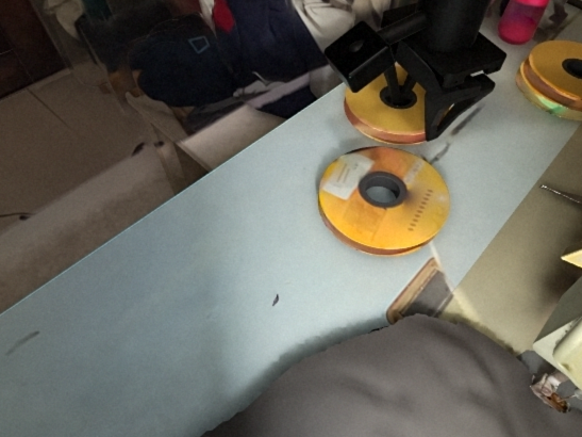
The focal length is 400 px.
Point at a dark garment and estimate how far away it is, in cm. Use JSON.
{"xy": [185, 52], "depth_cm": 89.2}
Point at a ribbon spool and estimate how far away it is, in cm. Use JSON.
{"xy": [560, 65], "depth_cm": 48.0}
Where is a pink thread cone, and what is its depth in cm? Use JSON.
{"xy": [515, 21], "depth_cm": 53.1}
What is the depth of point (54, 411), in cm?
26.5
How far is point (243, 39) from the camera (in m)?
0.835
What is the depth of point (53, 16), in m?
1.406
